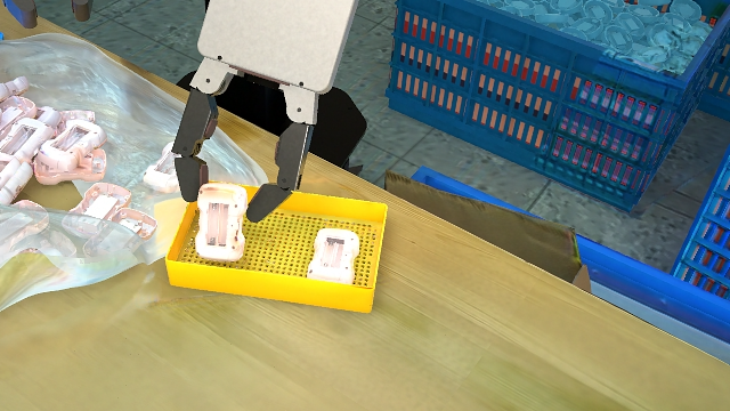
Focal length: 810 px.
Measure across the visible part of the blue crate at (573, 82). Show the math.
True size ~ 89.9 cm
Edges: (387, 106), (696, 106)
Size in the image = 696 - 387 = 309 px
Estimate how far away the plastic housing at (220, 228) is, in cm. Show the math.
True size ~ 8.9 cm
Edges: (219, 261), (223, 182)
Size in the image = sqrt((223 - 219)**2 + (261 - 182)**2) = 79 px
Depth = focal length * true size / size in the image = 810 * 8.9 / 79 = 91.3 cm
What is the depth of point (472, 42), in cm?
224.4
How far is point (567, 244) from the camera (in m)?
1.283
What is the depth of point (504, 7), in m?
2.298
